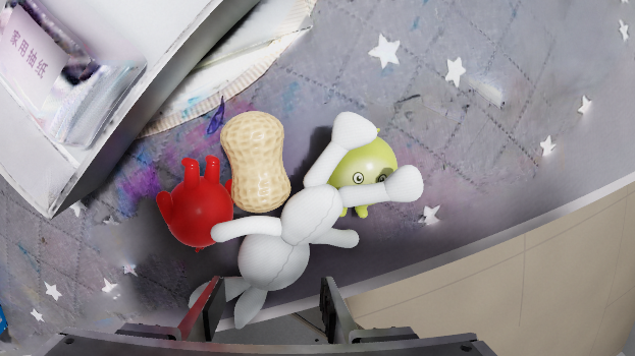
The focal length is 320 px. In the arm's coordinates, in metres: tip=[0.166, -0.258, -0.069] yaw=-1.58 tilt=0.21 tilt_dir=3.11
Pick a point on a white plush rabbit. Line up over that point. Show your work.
White plush rabbit: at (279, 257)
Going straight down, the gripper lands at: (273, 276)
Offset right in the image: about 0.005 m
Offset up in the image: about 0.015 m
Image right, in the arm's axes = (cos(yaw), sin(yaw)) = (cos(-1.58), sin(-1.58)) = (-0.009, -1.000)
Image up, in the arm's axes = (-sin(yaw), cos(yaw)) = (1.000, -0.009)
Move = offset right * image right + offset up * image up = 0.005 * (-0.009, -1.000) + 0.015 * (1.000, -0.009) = (0.015, -0.005) m
New position = tip + move = (0.166, -0.258) + (0.015, -0.005) = (0.181, -0.263) m
Distance to move = sqrt(0.015^2 + (-0.005)^2) = 0.016 m
Lined up before the move (within 0.02 m)? 0.016 < 0.02, so yes
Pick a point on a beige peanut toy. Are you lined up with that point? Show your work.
Beige peanut toy: at (254, 165)
Going straight down, the gripper lands at: (273, 276)
Offset right in the image: about -0.011 m
Offset up in the image: about 0.075 m
Image right, in the arm's axes = (cos(yaw), sin(yaw)) = (cos(-1.58), sin(-1.58)) = (-0.009, -1.000)
Image up, in the arm's axes = (-sin(yaw), cos(yaw)) = (1.000, -0.009)
Move = offset right * image right + offset up * image up = -0.011 * (-0.009, -1.000) + 0.075 * (1.000, -0.009) = (0.075, 0.010) m
New position = tip + move = (0.166, -0.258) + (0.075, 0.010) = (0.241, -0.248) m
Distance to move = sqrt(0.075^2 + 0.010^2) = 0.076 m
Lined up (within 0.02 m)? 0.076 >= 0.02, so no
